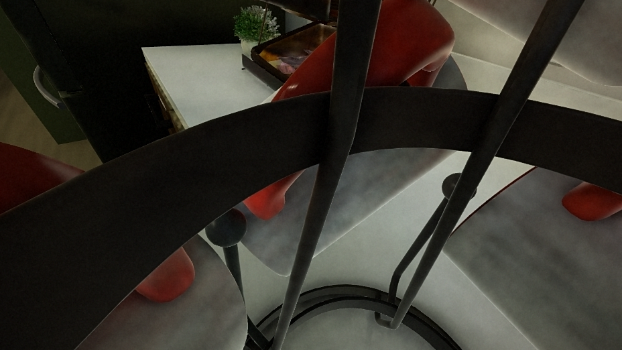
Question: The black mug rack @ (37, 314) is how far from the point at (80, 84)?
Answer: About 109.5 centimetres apart.

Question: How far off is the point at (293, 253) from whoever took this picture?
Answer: Estimated at 9.3 centimetres.

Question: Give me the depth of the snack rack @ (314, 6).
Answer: I'd estimate 40.6 centimetres.

